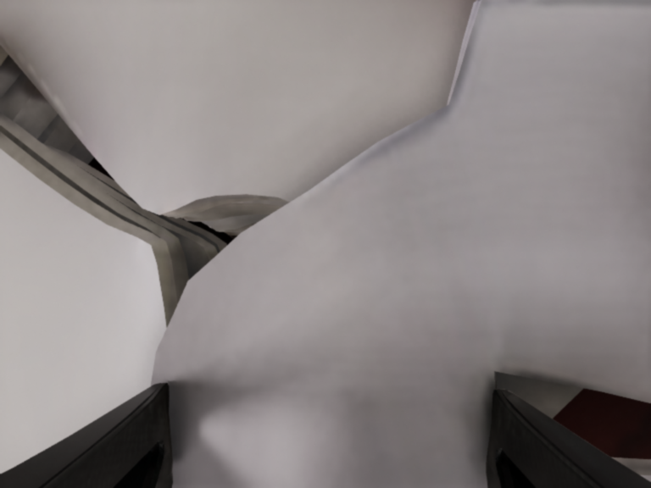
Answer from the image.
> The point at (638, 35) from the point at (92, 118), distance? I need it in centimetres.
The distance is about 13.4 centimetres.
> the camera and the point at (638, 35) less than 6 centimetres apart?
No
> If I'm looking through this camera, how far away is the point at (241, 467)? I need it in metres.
The camera is 0.093 metres from the point at (241, 467).
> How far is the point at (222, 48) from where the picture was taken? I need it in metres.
The camera is 0.108 metres from the point at (222, 48).
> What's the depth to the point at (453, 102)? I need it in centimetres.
Somewhere near 9.2 centimetres.
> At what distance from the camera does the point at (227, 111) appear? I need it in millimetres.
Around 108 millimetres.
